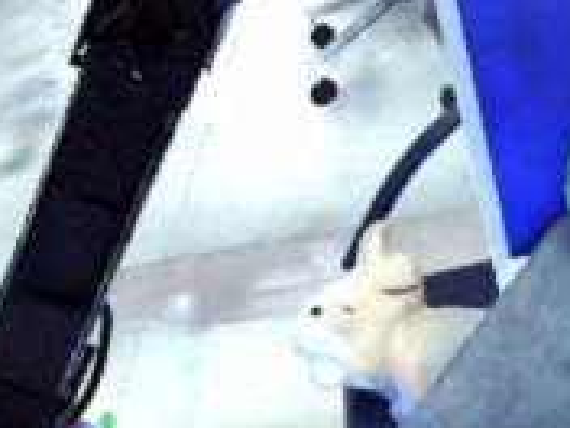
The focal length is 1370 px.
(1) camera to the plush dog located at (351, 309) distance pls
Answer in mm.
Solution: That's 1330 millimetres.
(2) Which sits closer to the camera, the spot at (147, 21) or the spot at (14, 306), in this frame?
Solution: The spot at (147, 21), it seems.
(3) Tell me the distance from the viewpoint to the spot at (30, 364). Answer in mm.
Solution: Approximately 715 millimetres.
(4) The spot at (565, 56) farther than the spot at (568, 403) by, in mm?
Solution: Roughly 121 millimetres farther from the camera.
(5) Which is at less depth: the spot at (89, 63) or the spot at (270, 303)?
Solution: The nearer one is the spot at (89, 63).
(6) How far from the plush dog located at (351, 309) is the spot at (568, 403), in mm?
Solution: Estimated: 544 millimetres.
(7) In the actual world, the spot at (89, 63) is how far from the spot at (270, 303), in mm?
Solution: That's roughly 1891 millimetres.
